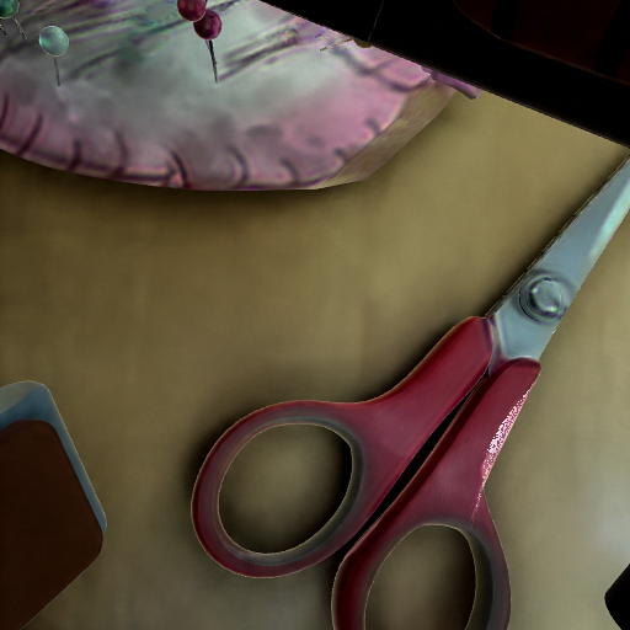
Check whether the distance from the camera to the red handled scissors at (481, 343) is below 3 inches. True or false? Answer: False
Estimate depth: the spot at pixel (571, 430). Tell me briefly. Answer: 5.1 inches, roughly.
What is the distance between the camera and the spot at pixel (460, 348)? Tell me briefly. Answer: Approximately 4.8 inches.
Distance, the spot at pixel (571, 430) to the red handled scissors at (481, 343)? Tell me briefly. Answer: It's about 1.1 inches.
Estimate the distance from the camera to the spot at pixel (576, 449). Tell me briefly. Answer: 5.1 inches.
Which of the spot at pixel (362, 582) and the spot at pixel (551, 240) is at the front, depth-wise? Tell me briefly. Answer: Looks like the spot at pixel (362, 582).
i need the depth for the spot at pixel (416, 80)
Tell me briefly. Answer: Somewhere near 4.8 inches.
